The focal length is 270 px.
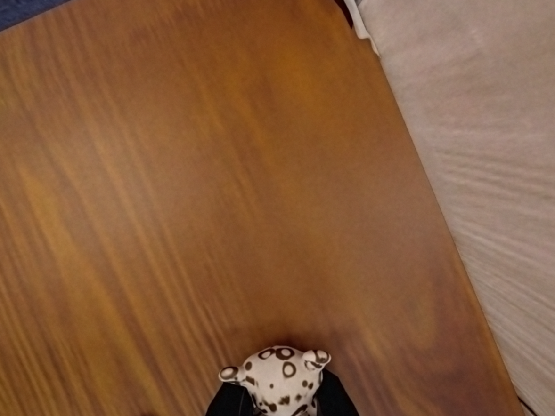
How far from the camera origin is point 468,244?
5.81 inches

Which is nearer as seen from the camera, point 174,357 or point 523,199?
point 523,199

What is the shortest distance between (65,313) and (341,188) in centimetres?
18.0

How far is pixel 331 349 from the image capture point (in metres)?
0.163

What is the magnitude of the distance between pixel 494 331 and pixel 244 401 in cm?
14.7

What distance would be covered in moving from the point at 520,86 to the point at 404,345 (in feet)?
0.472

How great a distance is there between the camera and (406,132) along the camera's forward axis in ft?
0.518

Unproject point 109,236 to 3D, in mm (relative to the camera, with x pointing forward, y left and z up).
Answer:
(163, 100, -17)

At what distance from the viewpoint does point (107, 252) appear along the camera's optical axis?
163 mm

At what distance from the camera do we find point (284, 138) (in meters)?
0.159

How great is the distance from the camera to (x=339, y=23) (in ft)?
0.513

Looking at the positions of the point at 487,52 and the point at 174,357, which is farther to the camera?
the point at 174,357

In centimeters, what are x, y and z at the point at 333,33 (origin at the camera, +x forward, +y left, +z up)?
(15.6, -3.3, 10.1)

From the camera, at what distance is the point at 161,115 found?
160 millimetres

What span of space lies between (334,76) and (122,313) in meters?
0.188

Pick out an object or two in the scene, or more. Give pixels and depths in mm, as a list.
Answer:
- white leopard spotted toy (286, 381): 122 mm

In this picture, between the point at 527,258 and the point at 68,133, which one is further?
the point at 68,133

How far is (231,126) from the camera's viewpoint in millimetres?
159
